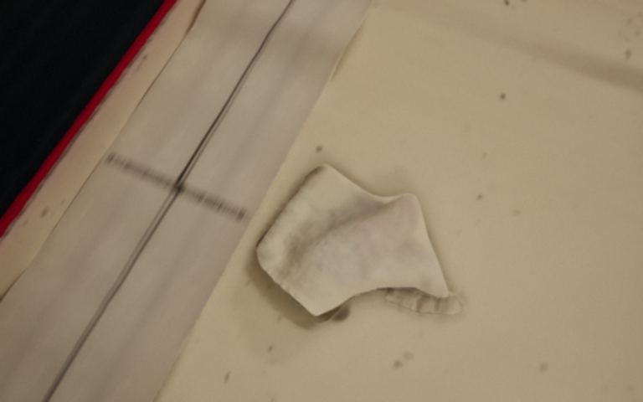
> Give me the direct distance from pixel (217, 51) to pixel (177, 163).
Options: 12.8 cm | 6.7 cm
12.8 cm
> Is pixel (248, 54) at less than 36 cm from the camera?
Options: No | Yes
No
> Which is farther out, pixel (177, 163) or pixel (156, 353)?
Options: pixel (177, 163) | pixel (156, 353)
pixel (177, 163)
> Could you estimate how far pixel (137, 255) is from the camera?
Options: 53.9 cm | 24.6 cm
53.9 cm
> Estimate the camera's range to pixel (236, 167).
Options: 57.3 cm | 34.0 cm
57.3 cm
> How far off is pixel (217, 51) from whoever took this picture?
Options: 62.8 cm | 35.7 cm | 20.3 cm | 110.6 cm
62.8 cm
